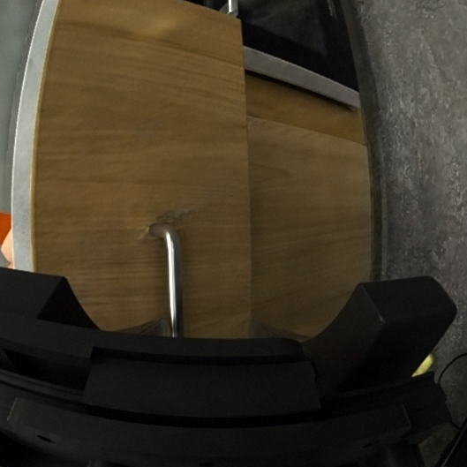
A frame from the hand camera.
From the current fingertip position, point [31, 234] is reached by moving 10 cm left, 4 cm up and 1 cm forward.
To center point [197, 119] on the tool axis, the gripper moves 1 cm left and 9 cm up.
Point [197, 119] lies ahead of the gripper tips, along the gripper axis, by 10 cm.
